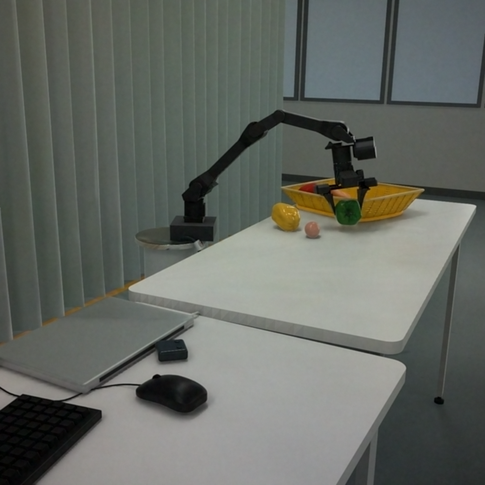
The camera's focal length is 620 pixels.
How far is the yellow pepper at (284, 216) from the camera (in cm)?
196.3
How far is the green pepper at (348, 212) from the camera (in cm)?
183.6
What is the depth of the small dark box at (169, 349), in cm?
108.5
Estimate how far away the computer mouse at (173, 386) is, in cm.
96.6
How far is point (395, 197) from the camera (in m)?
2.03
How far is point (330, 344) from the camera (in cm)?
120.5
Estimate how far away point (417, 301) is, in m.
1.31
